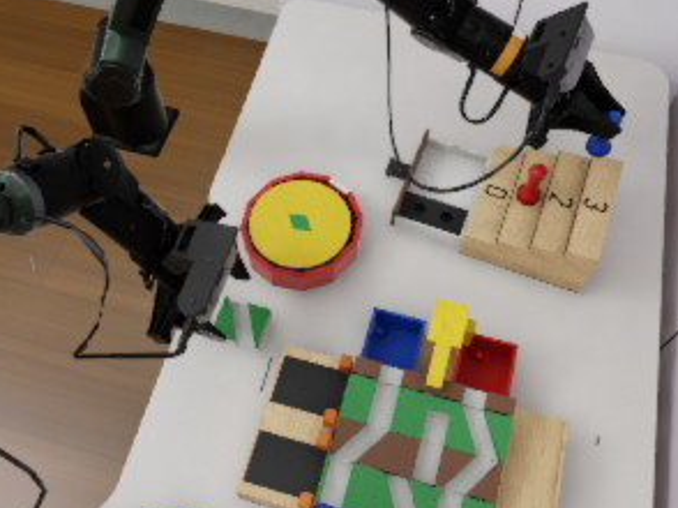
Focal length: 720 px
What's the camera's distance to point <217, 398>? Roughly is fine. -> 33 inches.
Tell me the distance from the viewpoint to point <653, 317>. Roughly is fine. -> 35 inches.
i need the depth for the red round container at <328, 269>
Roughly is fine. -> 34 inches.
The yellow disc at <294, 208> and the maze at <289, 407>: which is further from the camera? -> The yellow disc.
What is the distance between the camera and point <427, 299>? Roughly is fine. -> 35 inches.
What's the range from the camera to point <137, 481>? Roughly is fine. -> 31 inches.
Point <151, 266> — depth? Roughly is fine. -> 28 inches.
